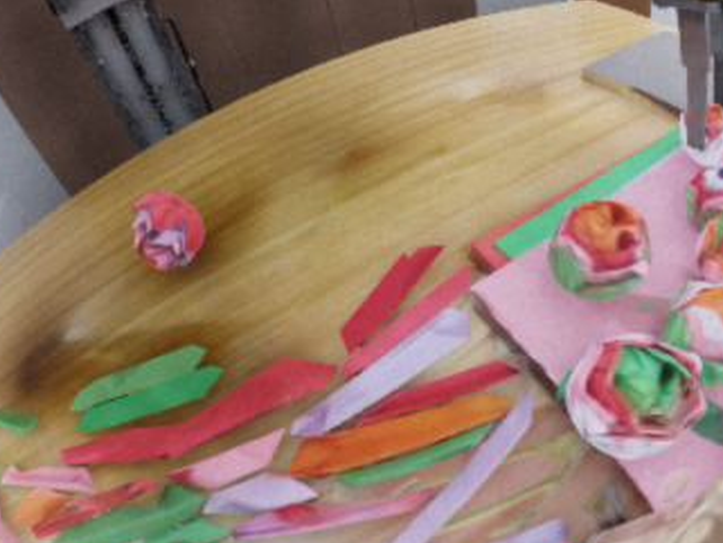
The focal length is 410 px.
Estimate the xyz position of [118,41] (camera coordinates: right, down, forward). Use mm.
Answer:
(-394, -404, 537)

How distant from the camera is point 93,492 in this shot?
0.155m

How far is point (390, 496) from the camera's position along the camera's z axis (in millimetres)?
142

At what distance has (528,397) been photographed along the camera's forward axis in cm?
16.1

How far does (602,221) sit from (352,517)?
0.516ft

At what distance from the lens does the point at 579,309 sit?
0.569 feet

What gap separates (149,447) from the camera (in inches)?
6.68

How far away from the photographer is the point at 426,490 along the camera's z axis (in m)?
0.141

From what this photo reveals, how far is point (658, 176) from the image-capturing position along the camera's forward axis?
22.7 cm

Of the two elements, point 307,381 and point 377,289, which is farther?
point 377,289

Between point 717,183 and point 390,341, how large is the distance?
212 mm

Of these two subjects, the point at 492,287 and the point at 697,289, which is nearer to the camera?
the point at 697,289

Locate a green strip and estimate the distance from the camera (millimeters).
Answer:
(181, 503), 148 millimeters

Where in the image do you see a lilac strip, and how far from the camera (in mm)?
(345, 402), 172 mm

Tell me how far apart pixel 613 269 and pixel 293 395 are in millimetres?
150

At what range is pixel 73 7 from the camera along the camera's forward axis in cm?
41.6

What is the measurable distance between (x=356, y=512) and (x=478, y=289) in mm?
114

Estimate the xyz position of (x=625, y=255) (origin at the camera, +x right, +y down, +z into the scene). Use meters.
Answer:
(0.107, -0.009, 0.144)

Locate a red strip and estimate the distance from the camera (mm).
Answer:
(66, 517), 146 mm

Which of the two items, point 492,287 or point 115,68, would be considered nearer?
point 492,287
